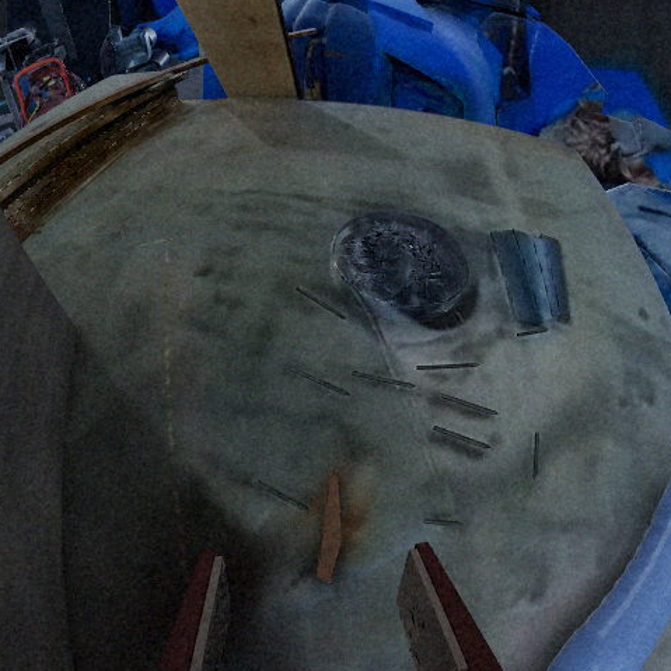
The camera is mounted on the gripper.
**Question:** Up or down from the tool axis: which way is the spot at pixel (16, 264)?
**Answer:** up

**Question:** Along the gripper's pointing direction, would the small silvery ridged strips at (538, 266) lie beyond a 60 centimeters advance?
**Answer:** nope

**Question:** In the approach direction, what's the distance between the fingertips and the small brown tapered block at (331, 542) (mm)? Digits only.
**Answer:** 95

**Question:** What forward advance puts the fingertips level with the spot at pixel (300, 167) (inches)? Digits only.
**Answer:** 15.6

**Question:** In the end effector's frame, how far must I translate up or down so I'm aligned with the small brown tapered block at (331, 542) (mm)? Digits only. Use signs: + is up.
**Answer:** -71

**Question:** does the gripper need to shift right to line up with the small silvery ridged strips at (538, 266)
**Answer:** yep

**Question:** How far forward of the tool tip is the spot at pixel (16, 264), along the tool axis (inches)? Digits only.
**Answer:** 5.8

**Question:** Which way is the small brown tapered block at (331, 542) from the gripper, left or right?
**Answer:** right

